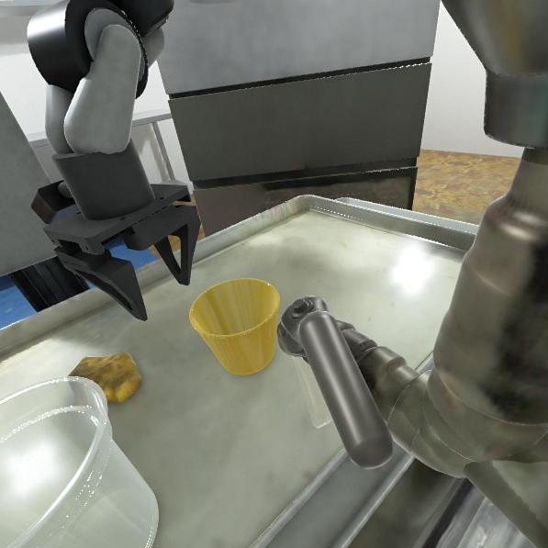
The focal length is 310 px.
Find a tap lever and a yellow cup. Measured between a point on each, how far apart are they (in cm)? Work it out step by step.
Tap lever: pixel (314, 329), depth ≈ 9.3 cm
Yellow cup: pixel (249, 321), depth ≈ 35.4 cm
Offset in the image plane ≈ 5.0 cm
Depth offset = 35.4 - 9.3 = 26.1 cm
Distance = sqrt(offset in the image plane^2 + depth offset^2) = sqrt(5.0^2 + 26.1^2) = 26.6 cm
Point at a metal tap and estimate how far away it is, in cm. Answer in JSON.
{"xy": [506, 335], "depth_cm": 6.1}
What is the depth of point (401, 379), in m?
0.11
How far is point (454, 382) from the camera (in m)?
0.08
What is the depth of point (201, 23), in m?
1.23
